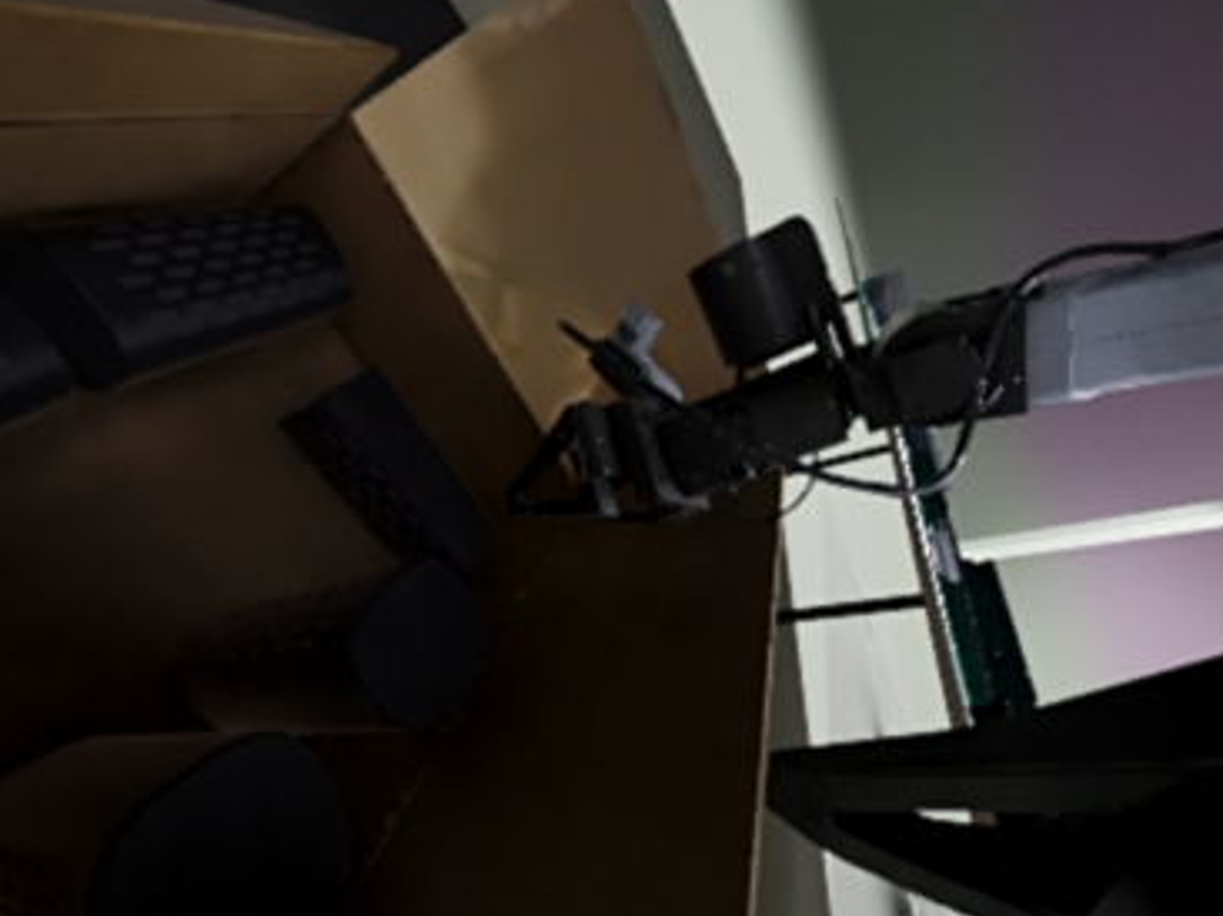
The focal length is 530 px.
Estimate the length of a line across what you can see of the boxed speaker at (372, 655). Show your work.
True size ≈ 22.4 cm
Endpoints: (184, 702), (487, 628)
Size in the image = √((487 − 184)² + (702 − 628)²) = 312 px
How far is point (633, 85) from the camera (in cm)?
41.7
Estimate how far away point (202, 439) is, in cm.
43.0
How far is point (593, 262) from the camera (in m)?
0.484
